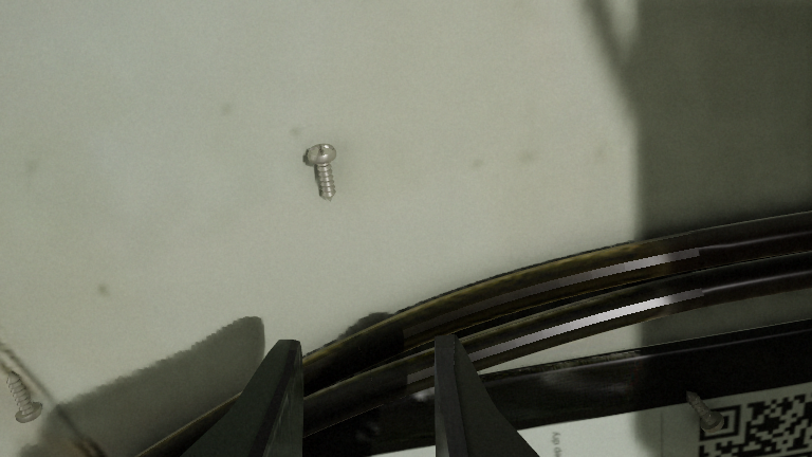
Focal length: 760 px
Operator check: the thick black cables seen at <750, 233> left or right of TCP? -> Right
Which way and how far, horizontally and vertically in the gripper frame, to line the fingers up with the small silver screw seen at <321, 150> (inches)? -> Left: 0.5 inches, up: 1.8 inches
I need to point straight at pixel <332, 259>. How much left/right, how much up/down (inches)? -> Left: 0.5 inches, up: 0.6 inches
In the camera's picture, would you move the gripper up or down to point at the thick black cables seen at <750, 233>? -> Up
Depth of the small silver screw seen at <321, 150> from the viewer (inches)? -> Approx. 6.8 inches
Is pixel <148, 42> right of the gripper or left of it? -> Left
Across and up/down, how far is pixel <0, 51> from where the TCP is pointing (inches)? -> Left: 3.2 inches, up: 2.7 inches
